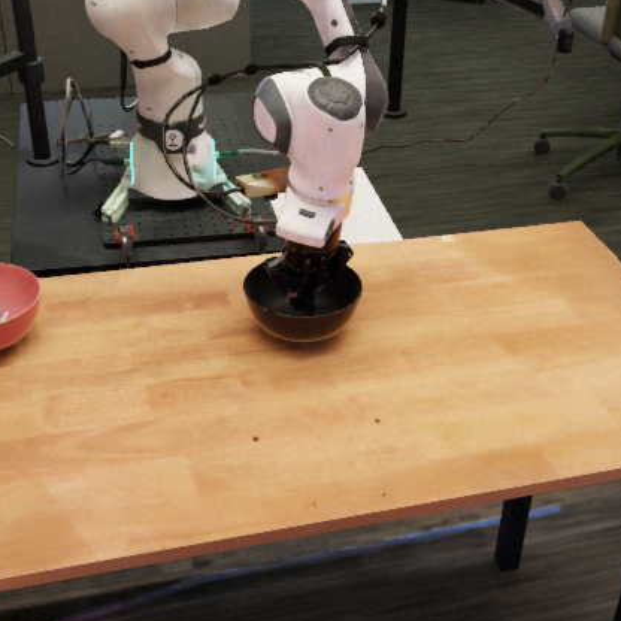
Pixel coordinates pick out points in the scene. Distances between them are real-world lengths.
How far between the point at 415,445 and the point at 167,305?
0.46 metres

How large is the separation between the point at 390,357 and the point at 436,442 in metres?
0.18

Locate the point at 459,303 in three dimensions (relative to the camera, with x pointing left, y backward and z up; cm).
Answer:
(-22.7, -151.5, 1.0)

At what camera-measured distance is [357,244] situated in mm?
1715

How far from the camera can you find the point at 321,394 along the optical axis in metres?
1.32

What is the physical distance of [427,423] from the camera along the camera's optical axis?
1.28 meters

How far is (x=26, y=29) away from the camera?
1.81 metres

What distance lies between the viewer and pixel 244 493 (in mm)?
1166

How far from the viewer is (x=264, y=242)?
1664 mm

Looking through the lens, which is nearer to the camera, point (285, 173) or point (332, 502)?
point (332, 502)

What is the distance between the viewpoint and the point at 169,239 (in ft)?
5.58

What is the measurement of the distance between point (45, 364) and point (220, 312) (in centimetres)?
26.3

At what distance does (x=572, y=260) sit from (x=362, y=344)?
0.44 metres

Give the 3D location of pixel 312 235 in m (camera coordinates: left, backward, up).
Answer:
(-0.003, -1.249, 0.095)

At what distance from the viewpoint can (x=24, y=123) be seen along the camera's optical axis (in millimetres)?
2113

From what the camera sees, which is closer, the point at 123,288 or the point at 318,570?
the point at 123,288

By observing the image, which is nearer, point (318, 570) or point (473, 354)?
point (473, 354)
